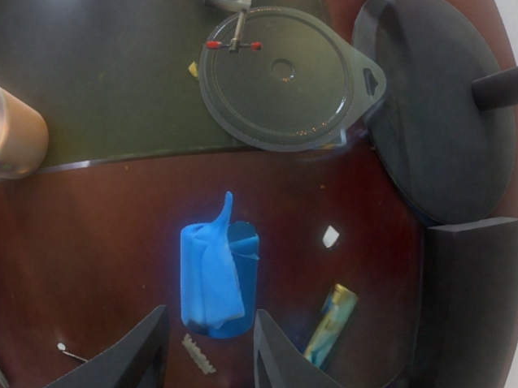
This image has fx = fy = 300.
The blue roll at (215, 299) is roughly 5 centimeters across.
In camera coordinates, the blue roll at (215, 299) has a depth of 16 centimeters.
